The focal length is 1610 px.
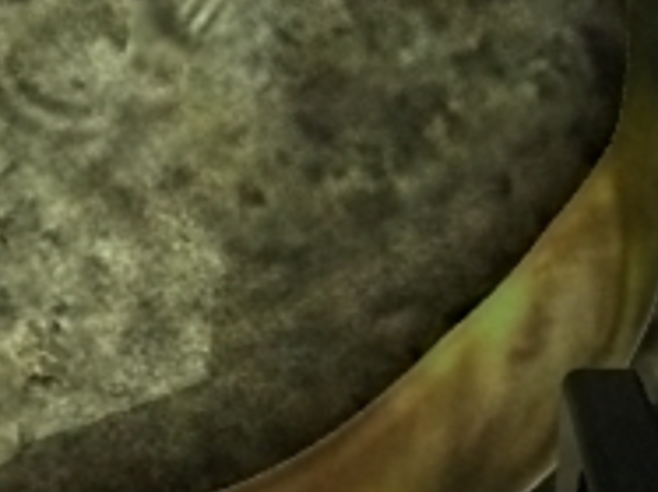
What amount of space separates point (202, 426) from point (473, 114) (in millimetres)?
84

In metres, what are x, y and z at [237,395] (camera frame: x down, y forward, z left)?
(0.029, 0.321, 0.018)

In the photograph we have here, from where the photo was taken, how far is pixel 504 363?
28.6cm

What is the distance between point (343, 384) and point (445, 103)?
0.201 feet

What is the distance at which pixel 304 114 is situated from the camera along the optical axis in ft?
0.98

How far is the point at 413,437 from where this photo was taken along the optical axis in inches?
11.52

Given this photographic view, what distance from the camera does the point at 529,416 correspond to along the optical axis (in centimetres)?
28.5

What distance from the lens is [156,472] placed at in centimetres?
32.9

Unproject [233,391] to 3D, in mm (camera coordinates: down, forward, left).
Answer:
(29, 321, 19)

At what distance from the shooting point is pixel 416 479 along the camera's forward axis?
29.2 centimetres

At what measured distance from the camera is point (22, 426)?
0.33 m

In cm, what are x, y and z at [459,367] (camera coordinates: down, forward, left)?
(2.2, 29.0, -2.3)

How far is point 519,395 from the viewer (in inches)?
11.20

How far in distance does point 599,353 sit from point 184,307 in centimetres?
8.2

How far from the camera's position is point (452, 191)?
0.30 metres
